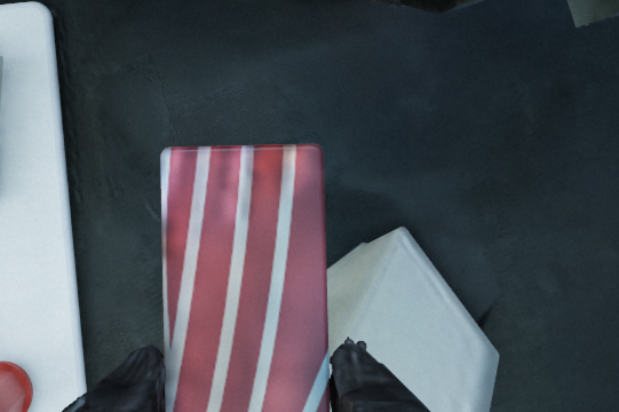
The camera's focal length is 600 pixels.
(1) Along the gripper's forward direction, how far do the fingertips have left to the red bottle at x=1, y=393 in inches?
Solution: 3.8 in.
(2) Where does the red bottle at x=1, y=393 sit laterally compared with the fingertips in inches?
Solution: Left: 4.4 in.
